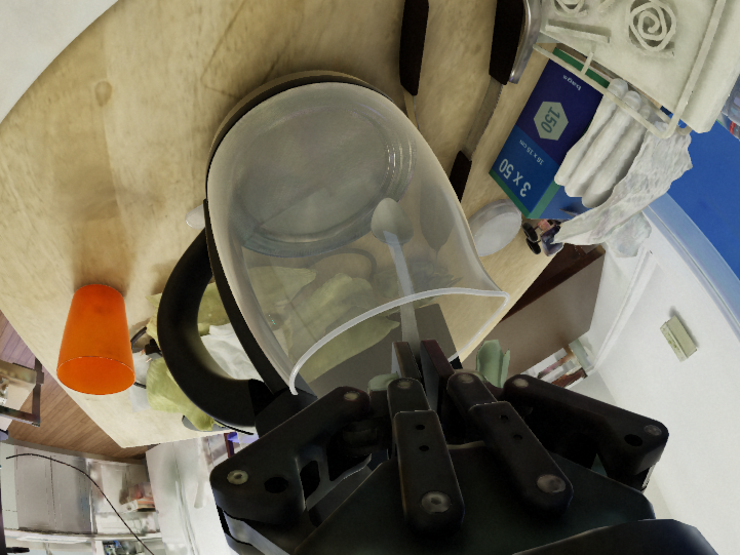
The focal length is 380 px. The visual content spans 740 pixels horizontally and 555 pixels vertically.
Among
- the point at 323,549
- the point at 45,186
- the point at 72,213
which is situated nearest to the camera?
the point at 323,549

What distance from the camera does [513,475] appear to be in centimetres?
7.2

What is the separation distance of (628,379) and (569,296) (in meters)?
0.793

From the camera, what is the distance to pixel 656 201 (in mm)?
704

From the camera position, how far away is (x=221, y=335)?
333mm

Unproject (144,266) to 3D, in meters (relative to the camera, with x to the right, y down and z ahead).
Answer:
(-0.206, -0.011, 0.304)

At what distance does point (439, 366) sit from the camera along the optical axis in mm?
138

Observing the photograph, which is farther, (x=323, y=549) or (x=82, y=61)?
(x=82, y=61)

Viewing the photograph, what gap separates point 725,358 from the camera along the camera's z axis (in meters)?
0.584

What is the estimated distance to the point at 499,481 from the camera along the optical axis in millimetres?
77

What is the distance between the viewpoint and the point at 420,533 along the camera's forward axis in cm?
6.1

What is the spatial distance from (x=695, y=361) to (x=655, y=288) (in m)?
0.249

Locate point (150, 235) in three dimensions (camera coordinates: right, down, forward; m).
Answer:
(-0.185, -0.036, 0.283)

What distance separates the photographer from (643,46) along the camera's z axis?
0.547 feet

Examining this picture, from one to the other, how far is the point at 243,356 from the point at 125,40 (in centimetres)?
29.5

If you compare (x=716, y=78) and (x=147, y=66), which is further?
(x=147, y=66)

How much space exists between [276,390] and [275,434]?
0.093m
